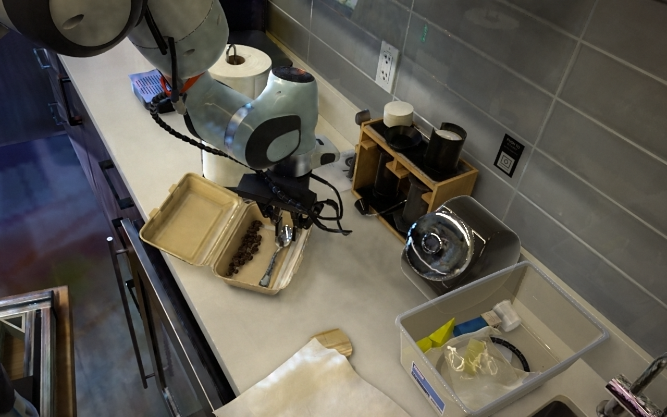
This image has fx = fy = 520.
- the wooden plaque at (337, 343) distance from viewpoint: 948 millimeters
- camera depth of the clear plastic bin at (563, 329): 968 millimeters
- the beige takeout container at (197, 216) depth (from camera): 1113 millimeters
